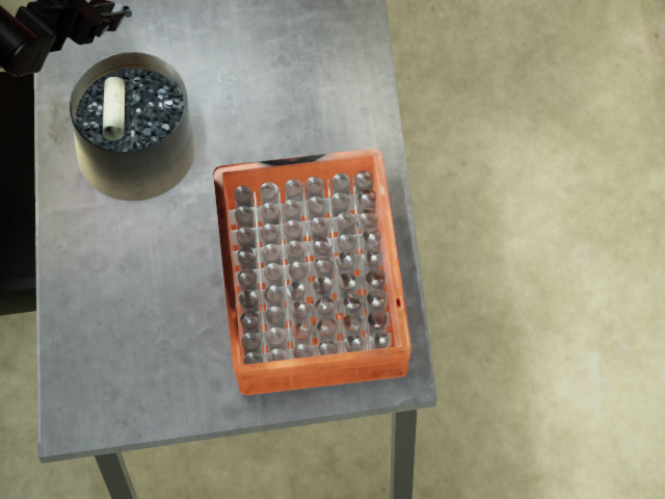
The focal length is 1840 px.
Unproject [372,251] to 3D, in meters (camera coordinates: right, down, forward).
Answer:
(0.071, 0.003, 3.270)

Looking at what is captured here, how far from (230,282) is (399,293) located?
29.7cm

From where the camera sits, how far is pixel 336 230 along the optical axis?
3373mm

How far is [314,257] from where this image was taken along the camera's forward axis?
3.31 metres

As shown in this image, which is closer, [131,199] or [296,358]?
[296,358]

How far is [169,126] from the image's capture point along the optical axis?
10.985ft

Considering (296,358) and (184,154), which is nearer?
(296,358)

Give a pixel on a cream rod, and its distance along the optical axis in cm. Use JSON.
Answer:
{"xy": [116, 102], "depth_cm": 333.3}

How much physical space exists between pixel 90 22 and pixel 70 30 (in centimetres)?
4.0

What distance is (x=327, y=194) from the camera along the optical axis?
134.39 inches

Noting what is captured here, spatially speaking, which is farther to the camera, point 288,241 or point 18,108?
point 18,108

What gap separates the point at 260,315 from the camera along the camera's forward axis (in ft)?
10.70

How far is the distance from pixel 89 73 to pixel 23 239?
30.03 inches

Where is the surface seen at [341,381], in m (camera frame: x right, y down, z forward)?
(0.016, 0.232, 3.241)

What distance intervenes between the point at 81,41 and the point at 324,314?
2.156 ft

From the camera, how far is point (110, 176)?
3.36 m

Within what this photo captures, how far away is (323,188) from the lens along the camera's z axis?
131.64 inches

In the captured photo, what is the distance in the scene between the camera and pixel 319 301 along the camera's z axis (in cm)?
322.8

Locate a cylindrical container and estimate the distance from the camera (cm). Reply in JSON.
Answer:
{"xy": [95, 165], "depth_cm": 336.0}
